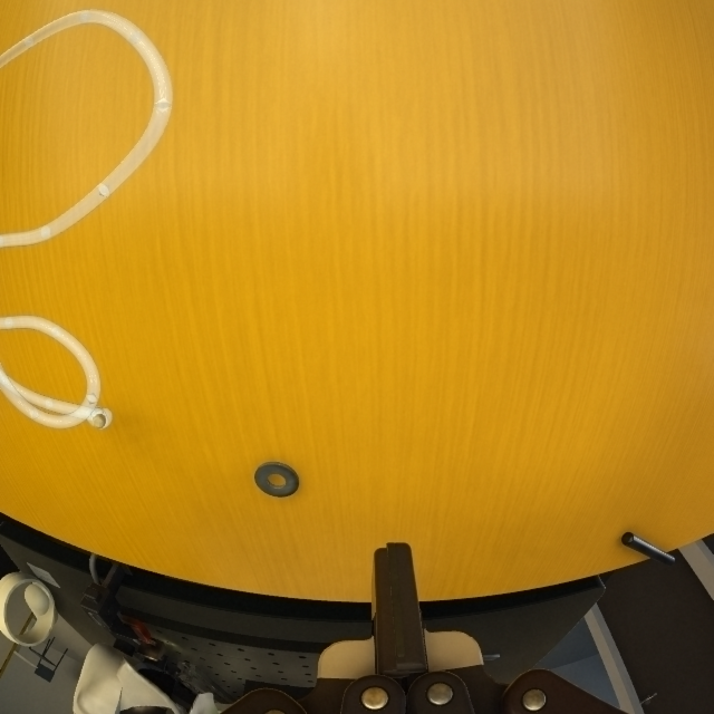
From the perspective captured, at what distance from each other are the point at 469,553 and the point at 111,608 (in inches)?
9.94

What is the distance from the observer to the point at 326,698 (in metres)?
0.049

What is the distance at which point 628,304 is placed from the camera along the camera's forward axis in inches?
4.79

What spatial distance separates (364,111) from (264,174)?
3.9 cm

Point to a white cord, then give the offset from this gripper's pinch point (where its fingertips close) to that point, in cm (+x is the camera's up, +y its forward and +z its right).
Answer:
(142, 153), offset (13.0, 0.4, -8.4)

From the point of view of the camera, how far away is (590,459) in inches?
5.99

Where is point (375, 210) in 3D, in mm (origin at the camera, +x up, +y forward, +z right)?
(48, 112, 6)

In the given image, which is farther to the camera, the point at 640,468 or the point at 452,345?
the point at 640,468

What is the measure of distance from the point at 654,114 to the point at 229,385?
0.214 meters

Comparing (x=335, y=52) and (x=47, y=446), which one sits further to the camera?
(x=47, y=446)

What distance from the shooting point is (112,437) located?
0.148 m

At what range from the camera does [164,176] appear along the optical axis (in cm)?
10.5

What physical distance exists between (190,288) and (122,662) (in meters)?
0.348

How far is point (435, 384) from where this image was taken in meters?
0.135

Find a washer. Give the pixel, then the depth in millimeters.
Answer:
[269,486], 152 millimeters

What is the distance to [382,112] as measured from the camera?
0.323ft

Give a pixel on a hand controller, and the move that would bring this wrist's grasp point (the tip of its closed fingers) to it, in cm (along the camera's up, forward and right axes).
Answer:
(49,617), offset (-22.7, 12.4, -34.7)

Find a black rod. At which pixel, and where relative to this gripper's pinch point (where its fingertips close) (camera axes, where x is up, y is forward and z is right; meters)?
(637,546), offset (-0.073, 0.082, 0.187)

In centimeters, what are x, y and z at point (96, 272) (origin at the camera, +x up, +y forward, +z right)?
(3.4, 11.7, -10.6)

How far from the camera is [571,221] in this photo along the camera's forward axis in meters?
0.111

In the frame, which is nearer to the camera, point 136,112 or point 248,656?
point 136,112
